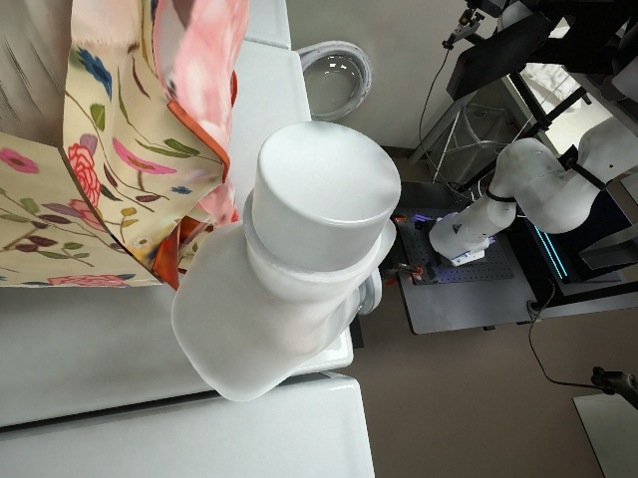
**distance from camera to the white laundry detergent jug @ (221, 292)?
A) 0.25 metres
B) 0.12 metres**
B)

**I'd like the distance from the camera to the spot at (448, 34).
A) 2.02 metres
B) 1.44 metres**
B)

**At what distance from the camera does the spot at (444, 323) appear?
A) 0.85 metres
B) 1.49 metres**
A)

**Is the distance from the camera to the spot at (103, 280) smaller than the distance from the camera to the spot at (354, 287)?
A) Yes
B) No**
B)

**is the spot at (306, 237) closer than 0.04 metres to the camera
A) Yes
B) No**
B)

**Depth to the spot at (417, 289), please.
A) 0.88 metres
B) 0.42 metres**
A)

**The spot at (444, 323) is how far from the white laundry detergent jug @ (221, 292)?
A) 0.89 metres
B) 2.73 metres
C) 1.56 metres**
A)

